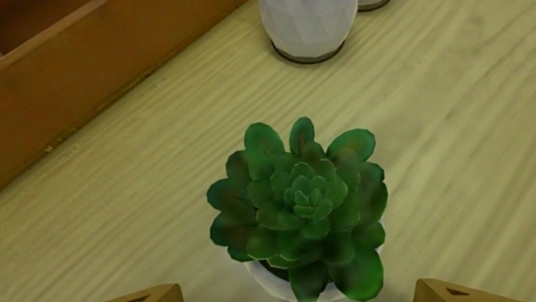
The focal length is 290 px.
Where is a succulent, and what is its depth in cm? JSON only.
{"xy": [286, 228], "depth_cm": 8.1}
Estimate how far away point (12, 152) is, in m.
0.153
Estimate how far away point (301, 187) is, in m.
0.085
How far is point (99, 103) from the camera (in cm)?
17.4
